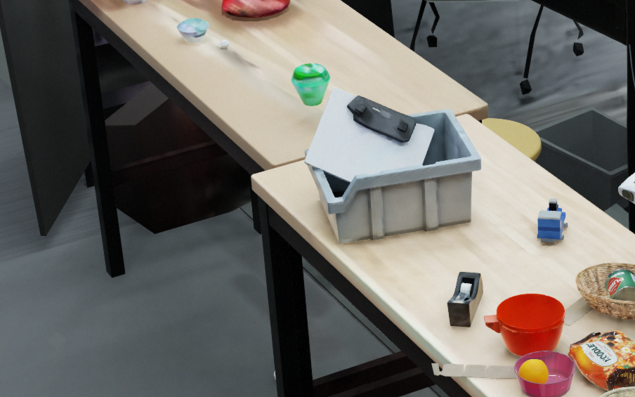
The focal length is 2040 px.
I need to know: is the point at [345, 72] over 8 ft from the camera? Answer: Yes.
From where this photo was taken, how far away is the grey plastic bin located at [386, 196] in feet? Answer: 14.7
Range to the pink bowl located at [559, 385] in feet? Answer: 12.8
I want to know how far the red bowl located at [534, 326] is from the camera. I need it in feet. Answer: 13.6
